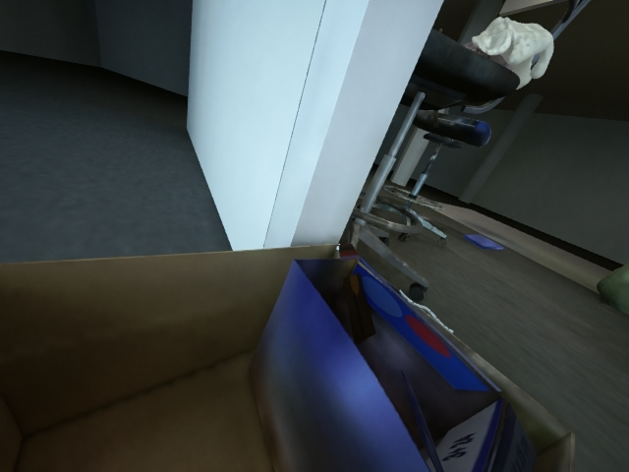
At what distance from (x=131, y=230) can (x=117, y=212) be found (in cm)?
12.4

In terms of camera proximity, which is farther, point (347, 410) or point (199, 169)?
point (199, 169)

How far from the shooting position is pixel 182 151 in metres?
1.569

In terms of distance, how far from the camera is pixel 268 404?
0.318m

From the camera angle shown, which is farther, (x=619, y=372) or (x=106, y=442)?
(x=619, y=372)

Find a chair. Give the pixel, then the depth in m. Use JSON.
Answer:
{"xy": [438, 89], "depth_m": 0.618}

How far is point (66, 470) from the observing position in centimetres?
24.5

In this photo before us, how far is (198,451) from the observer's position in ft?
0.951

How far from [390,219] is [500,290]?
0.872 meters

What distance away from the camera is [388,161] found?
76.2 centimetres

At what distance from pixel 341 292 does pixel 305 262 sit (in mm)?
171

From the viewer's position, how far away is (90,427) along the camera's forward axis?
0.279 metres

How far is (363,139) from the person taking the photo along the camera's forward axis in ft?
1.099

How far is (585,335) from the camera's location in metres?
1.035

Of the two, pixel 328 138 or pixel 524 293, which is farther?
pixel 524 293

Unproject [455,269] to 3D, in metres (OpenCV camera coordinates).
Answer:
(0.858, 0.206, 1.254)

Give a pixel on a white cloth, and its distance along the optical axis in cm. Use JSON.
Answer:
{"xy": [518, 36], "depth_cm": 47.9}

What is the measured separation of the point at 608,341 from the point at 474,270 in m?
0.638

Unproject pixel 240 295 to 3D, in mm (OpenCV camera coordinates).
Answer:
(-127, 102, 352)
